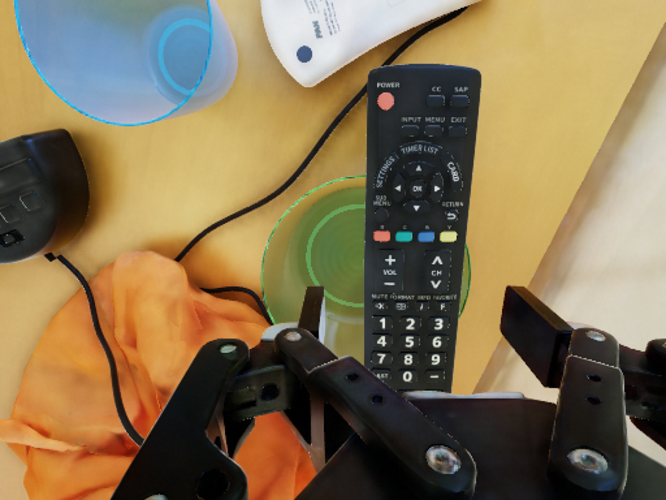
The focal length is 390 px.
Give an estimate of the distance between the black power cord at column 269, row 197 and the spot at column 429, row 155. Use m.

About 0.104 meters, straight-line.

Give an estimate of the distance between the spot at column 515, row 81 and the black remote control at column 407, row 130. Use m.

About 0.104 meters, straight-line.

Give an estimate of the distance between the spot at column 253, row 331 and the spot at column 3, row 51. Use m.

About 0.226 meters, straight-line.

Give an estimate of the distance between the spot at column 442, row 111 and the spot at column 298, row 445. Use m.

About 0.207 meters, straight-line.

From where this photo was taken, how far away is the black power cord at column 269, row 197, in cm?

Roughly 23.8 centimeters from the viewpoint.

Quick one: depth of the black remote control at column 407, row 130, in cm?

It's 17.2 centimeters away.

